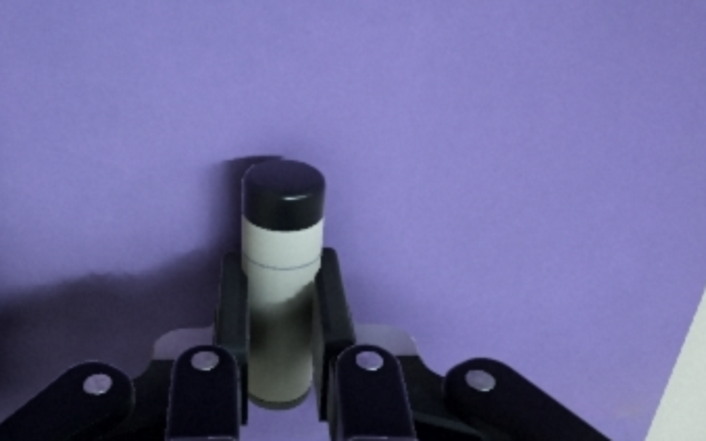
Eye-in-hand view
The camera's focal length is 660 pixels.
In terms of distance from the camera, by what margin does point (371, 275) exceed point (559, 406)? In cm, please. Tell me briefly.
by 6.0 cm
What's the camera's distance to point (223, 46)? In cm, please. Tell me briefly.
Roughly 14.1 cm from the viewpoint.
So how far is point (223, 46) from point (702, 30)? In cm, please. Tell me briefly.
Approximately 10.3 cm.
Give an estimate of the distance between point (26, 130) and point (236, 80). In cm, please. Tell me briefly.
~5.0 cm
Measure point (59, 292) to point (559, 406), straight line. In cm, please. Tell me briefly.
Roughly 12.2 cm.
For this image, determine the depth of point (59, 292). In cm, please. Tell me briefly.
Somewhere near 16.6 cm.
